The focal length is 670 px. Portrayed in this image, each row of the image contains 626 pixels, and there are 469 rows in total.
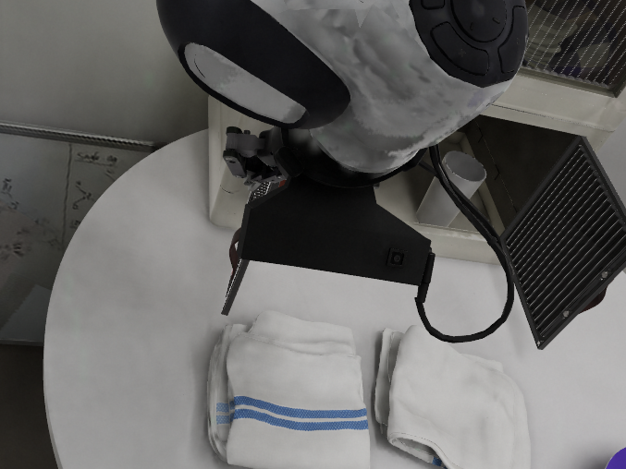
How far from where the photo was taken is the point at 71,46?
101.8cm

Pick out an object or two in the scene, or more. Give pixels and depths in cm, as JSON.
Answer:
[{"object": "striped cloth", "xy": [212, 390], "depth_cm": 70.0}, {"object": "white cloth", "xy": [430, 426], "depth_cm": 71.5}]

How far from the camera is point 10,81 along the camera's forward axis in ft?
3.445

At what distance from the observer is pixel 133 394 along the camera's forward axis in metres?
0.688

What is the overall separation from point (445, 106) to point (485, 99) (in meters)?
0.019

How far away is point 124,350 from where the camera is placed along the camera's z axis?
2.361 feet

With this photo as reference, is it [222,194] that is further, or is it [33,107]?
[33,107]

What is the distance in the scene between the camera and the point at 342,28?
0.995 ft

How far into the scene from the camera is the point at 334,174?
0.427 m

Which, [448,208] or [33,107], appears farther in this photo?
[33,107]

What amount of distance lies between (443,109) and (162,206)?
624 millimetres

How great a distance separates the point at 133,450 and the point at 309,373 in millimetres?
199

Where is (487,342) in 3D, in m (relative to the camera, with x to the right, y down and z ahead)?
(0.236, 0.146, 0.902)

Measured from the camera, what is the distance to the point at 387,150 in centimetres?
37.3

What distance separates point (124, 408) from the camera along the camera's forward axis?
67.5 cm

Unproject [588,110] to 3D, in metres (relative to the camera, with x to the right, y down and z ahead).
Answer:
(0.335, -0.151, 0.815)

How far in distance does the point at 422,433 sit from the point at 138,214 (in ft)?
1.454

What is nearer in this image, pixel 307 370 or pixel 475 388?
pixel 307 370
